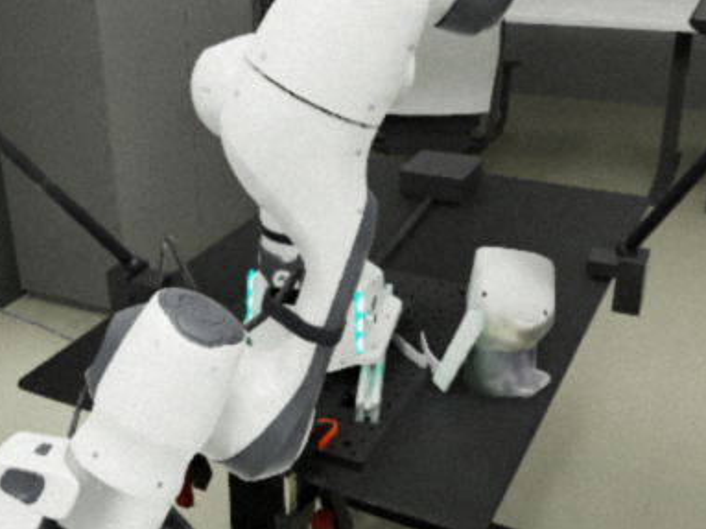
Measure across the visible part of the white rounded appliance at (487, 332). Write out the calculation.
True span ≈ 19.7 cm
Opposite edges: (436, 383), (553, 269)
Apparent span = √((553 − 436)² + (383 − 269)²) = 163 px
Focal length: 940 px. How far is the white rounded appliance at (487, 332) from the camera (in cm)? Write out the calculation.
Depth = focal length × true span ÷ apparent span = 940 × 19.7 ÷ 163 = 113.6 cm
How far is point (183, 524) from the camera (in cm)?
74.5
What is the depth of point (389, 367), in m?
1.161
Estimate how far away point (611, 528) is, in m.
2.083
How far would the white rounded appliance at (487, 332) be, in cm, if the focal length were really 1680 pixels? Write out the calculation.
Depth = focal length × true span ÷ apparent span = 1680 × 19.7 ÷ 163 = 203.0 cm
